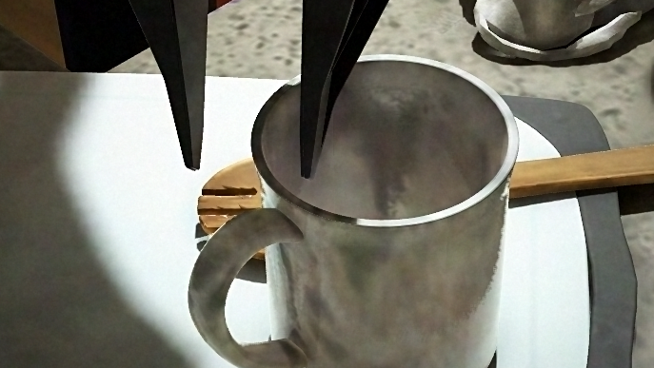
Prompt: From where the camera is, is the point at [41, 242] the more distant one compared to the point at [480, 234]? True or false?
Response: true

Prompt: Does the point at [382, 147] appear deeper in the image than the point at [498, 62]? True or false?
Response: false

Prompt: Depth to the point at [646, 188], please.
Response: 30.1 inches

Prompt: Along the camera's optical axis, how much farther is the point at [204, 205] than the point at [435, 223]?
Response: 5.6 inches

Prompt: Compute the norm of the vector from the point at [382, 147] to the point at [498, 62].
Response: 6.6 inches

